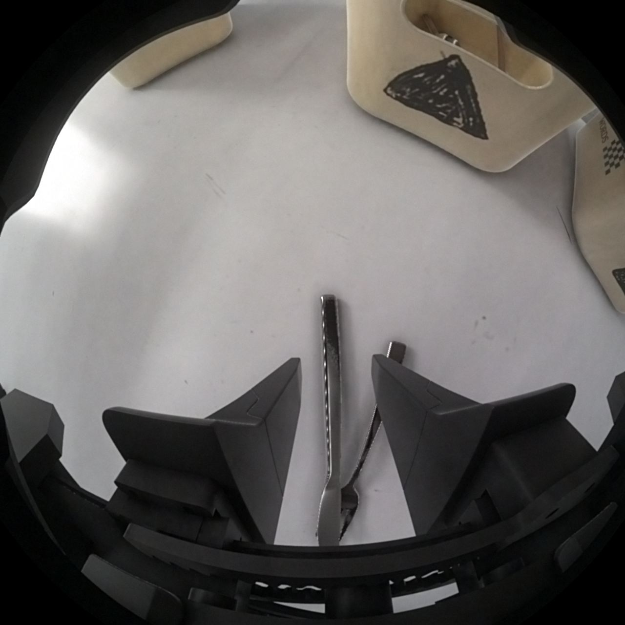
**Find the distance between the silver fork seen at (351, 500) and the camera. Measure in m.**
0.148 meters, roughly.

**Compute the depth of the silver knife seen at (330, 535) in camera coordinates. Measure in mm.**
Roughly 139 millimeters.

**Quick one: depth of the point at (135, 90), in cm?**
Somewhere near 17.3 centimeters.

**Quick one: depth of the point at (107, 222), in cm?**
Roughly 16.6 centimeters from the viewpoint.

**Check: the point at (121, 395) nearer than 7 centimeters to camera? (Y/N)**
N

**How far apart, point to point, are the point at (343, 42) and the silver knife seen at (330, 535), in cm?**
Straight line: 45.2 centimeters.

